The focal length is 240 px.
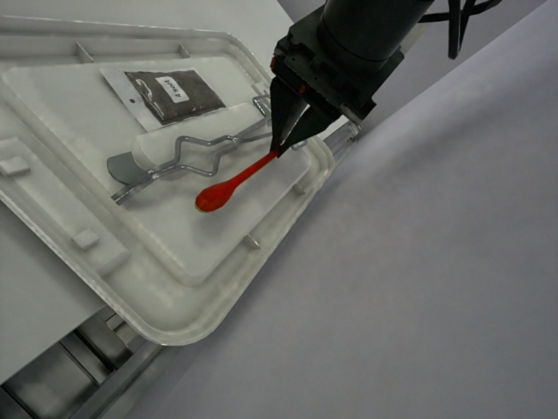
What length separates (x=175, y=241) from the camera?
15.7 cm

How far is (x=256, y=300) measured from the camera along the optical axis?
157mm

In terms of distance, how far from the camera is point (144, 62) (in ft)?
0.683

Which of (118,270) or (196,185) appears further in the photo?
(196,185)

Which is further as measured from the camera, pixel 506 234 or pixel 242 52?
pixel 242 52

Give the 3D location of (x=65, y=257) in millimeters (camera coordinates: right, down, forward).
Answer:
(-97, 22, 111)

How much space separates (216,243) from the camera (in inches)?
6.90

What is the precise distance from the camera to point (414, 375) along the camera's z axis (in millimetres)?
54

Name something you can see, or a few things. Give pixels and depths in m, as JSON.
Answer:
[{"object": "red thin spatula", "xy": [203, 204], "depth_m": 0.151}, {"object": "small bag", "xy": [166, 90], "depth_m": 0.200}]

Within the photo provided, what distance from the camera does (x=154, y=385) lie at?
15.4 centimetres

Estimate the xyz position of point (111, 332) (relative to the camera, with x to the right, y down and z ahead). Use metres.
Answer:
(-0.095, 0.069, 0.138)

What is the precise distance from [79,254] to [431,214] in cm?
16.9

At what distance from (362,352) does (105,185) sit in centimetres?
15.8

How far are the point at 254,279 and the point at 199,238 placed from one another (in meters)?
0.060

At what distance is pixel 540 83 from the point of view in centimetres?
14.5

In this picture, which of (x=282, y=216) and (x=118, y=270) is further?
(x=282, y=216)

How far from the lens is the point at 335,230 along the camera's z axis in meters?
0.170

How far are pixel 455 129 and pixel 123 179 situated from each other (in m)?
0.229
